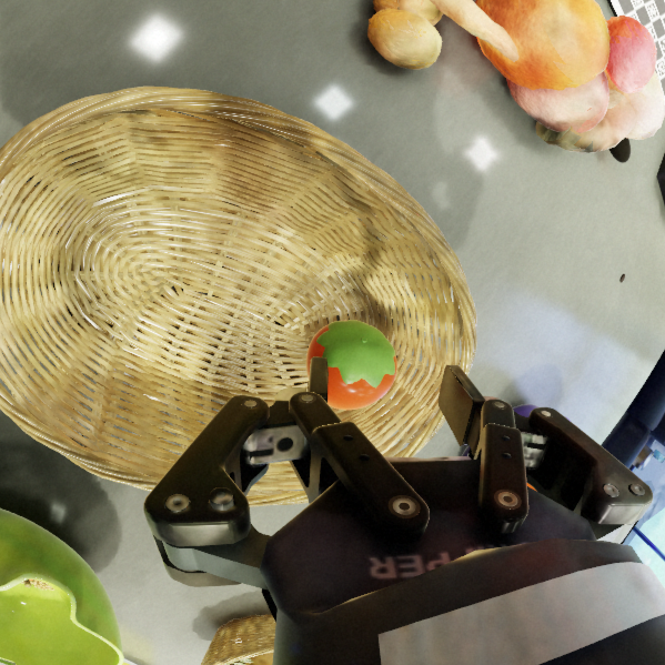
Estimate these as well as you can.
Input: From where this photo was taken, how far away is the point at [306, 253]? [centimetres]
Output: Its depth is about 18cm.
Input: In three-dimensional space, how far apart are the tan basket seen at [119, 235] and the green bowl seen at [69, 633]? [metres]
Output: approx 0.33m
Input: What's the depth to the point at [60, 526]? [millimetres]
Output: Looks like 193mm.
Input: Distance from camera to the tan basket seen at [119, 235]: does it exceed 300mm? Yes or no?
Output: No.
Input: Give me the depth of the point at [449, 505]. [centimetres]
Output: The point at [449, 505] sits about 8cm away.
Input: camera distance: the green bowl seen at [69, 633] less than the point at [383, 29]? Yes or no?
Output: No.
